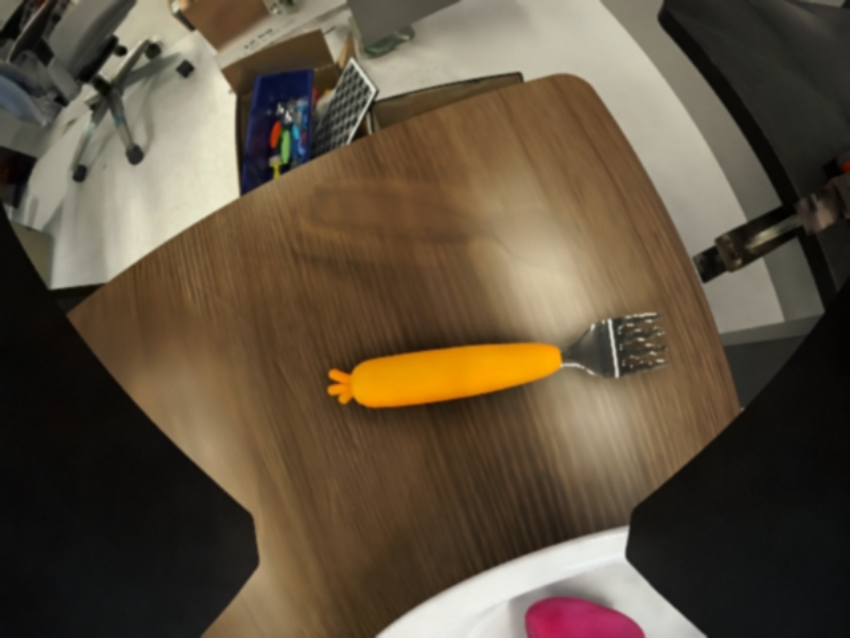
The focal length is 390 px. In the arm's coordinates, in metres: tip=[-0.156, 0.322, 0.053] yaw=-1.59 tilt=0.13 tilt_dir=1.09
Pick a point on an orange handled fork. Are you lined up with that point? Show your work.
Orange handled fork: pixel (448, 367)
Where the gripper would land: (462, 441)
Error right in the picture ~ -0.005 m
Error up in the picture ~ 0.034 m
Picture right, in the arm's axes = (cos(yaw), sin(yaw)) = (cos(-1.59), sin(-1.59)) = (-0.019, -1.000)
Picture up, in the arm's axes = (-sin(yaw), cos(yaw)) = (1.000, -0.019)
Move = error right * picture right + error up * picture up = -0.005 * (-0.019, -1.000) + 0.034 * (1.000, -0.019) = (0.034, 0.004) m
New position = tip + move = (-0.156, 0.322) + (0.034, 0.004) = (-0.122, 0.326) m
Distance to move = sqrt(0.034**2 + 0.004**2) = 0.034 m
Lined up (within 0.02 m)? 0.034 >= 0.02, so no
